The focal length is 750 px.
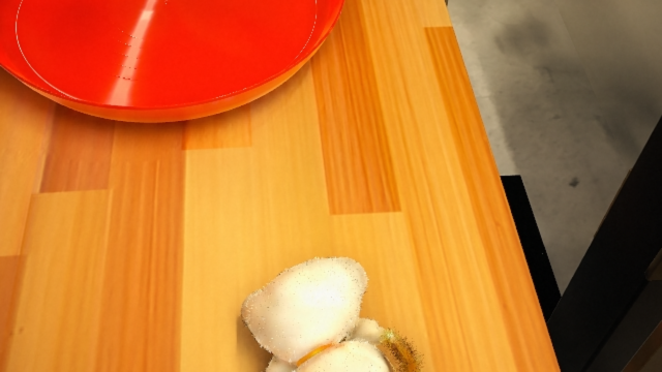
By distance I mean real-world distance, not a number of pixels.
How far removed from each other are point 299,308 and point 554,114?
0.981 meters

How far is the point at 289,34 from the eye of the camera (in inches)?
14.74

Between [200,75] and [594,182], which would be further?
[594,182]

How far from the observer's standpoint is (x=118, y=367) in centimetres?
26.4

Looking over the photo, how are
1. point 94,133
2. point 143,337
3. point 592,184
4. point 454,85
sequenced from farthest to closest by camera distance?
point 592,184
point 454,85
point 94,133
point 143,337

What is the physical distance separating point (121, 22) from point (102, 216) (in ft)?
0.382

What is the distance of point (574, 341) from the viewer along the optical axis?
2.426ft

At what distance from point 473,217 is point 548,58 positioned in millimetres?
980

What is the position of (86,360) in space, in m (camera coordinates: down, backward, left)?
(0.062, -0.265, 0.087)

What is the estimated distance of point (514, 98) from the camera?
3.800ft

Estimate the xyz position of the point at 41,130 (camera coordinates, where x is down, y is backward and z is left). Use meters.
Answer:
(-0.025, -0.333, 0.129)

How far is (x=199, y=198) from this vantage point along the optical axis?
0.312 m

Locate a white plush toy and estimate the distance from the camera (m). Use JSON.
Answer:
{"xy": [316, 292], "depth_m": 0.239}

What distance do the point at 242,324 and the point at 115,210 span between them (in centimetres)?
7.6

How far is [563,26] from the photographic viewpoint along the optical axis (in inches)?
49.96

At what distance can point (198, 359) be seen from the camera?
0.267 metres

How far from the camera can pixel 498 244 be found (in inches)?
11.93

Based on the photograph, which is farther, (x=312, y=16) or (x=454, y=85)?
(x=312, y=16)
